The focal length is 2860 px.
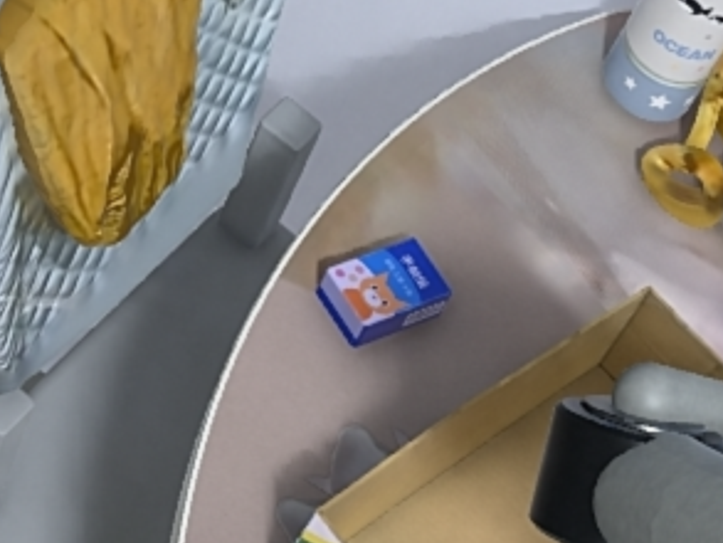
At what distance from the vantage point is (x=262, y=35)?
1998mm

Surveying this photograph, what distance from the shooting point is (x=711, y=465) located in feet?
4.328

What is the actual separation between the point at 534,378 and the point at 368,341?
123 mm

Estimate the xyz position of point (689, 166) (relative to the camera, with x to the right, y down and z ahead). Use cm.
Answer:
(22.8, -7.3, 197.6)

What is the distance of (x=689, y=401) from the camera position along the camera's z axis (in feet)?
4.576

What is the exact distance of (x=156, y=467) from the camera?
6.824 ft

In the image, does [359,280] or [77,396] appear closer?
[359,280]

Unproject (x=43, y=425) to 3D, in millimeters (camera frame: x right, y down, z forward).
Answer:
(-228, 111, 2072)

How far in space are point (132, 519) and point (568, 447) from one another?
727mm

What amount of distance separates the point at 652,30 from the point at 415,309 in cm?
28.4

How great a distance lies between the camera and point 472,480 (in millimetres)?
1791

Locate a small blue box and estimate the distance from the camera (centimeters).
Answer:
(386, 290), 182.6 centimeters

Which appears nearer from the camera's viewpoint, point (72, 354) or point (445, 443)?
point (445, 443)

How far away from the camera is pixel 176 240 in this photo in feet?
6.602

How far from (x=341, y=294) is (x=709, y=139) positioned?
324 mm

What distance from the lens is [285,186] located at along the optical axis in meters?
2.168

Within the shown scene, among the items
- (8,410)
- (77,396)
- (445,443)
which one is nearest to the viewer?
(445,443)

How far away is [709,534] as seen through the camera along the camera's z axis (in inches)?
50.42
